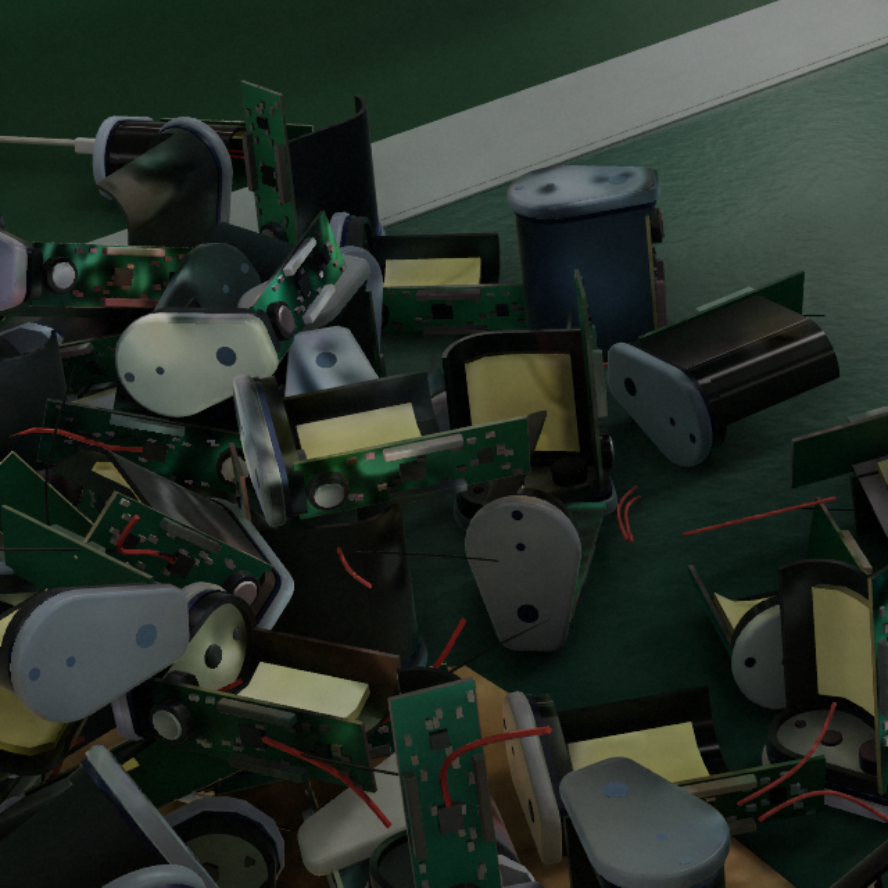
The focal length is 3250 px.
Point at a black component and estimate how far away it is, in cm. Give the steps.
Position in the image: (665, 394)
Edges: (631, 415), (822, 330)
Apparent size = √((822 − 631)² + (415 − 330)²) = 209 px
Physical size ≈ 4.7 cm
Distance = focal length × physical size ÷ apparent size = 3250 × 4.7 ÷ 209 = 73.1 cm
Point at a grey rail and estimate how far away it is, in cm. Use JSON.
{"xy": [691, 71], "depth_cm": 92.7}
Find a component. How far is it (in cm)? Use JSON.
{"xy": [308, 436], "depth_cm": 67.0}
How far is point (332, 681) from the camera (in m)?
0.59
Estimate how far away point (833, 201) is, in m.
0.84
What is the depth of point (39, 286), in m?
0.72
